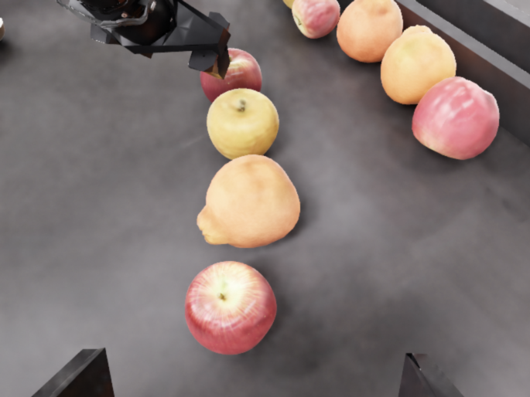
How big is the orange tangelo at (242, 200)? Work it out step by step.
Physical size ≈ 9.2 cm
Opposite edges: (206, 196), (300, 207)
Size in the image = √((300 − 206)² + (207 − 196)²) = 95 px
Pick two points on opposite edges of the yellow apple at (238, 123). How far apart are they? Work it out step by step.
Physical size ≈ 8.2 cm
Opposite edges: (207, 128), (278, 118)
Size in the image = √((278 − 207)² + (128 − 118)²) = 72 px
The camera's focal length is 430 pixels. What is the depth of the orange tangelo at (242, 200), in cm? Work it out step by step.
Distance = focal length × physical size ÷ size in the image = 430 × 9.2 ÷ 95 = 41.6 cm
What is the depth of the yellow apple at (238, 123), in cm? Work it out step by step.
Distance = focal length × physical size ÷ size in the image = 430 × 8.2 ÷ 72 = 49.0 cm
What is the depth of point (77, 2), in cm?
40.2
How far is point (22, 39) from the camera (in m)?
0.664
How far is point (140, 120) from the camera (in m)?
0.569
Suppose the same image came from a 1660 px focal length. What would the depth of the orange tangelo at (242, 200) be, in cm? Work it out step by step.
Distance = focal length × physical size ÷ size in the image = 1660 × 9.2 ÷ 95 = 160.8 cm
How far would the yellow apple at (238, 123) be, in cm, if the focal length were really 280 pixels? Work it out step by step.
Distance = focal length × physical size ÷ size in the image = 280 × 8.2 ÷ 72 = 31.9 cm
